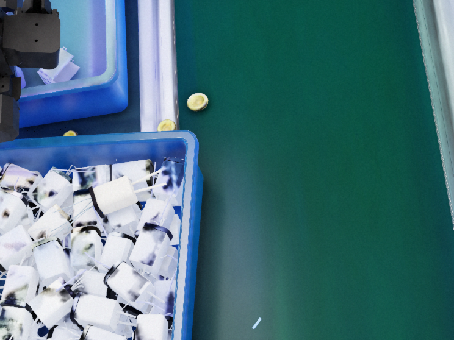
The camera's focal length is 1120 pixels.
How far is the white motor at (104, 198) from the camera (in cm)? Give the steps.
True size: about 3.0 cm
Opposite edges: (99, 185), (110, 212)
Size in pixels = sqrt((110 - 99)^2 + (212 - 185)^2) = 29 px
Distance from the camera = focal length * true size / size in pixels = 1120 * 3.0 / 29 = 115.9 cm
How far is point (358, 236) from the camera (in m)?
1.132
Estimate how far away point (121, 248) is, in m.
1.130
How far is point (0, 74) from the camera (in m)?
1.147
